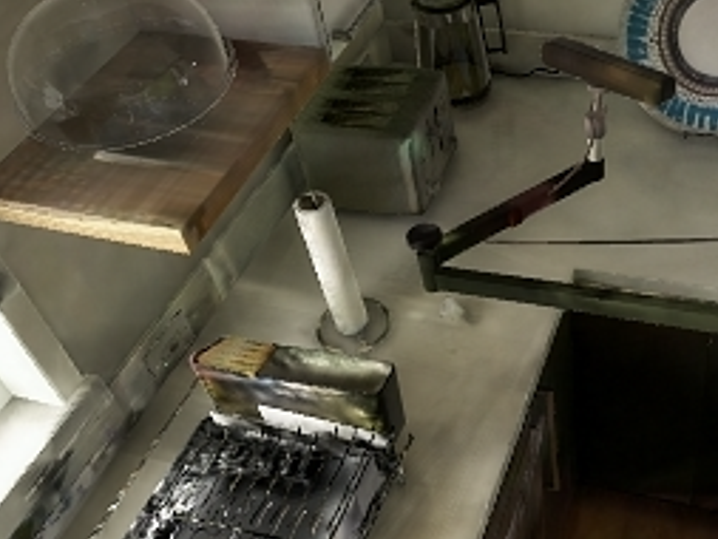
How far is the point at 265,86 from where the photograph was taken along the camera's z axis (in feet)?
4.358

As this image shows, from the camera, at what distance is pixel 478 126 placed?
2.078m

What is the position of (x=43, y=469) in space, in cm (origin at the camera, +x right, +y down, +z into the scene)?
(-46.7, 30.3, 142.7)

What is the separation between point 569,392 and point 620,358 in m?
0.149

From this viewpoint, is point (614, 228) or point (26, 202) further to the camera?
point (614, 228)

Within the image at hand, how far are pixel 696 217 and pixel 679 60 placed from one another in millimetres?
377

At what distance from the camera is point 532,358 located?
1550mm

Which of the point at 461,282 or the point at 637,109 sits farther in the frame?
the point at 637,109

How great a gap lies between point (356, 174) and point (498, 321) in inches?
17.46

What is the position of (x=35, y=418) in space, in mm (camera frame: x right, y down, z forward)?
(-491, 232, 1469)

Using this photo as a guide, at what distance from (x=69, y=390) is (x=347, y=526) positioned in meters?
0.511

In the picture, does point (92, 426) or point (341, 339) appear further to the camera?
point (341, 339)

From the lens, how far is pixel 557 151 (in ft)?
6.416

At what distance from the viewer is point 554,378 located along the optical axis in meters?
1.770

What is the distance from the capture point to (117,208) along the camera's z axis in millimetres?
1179

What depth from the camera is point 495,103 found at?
6.992 feet

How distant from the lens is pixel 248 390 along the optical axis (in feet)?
4.735

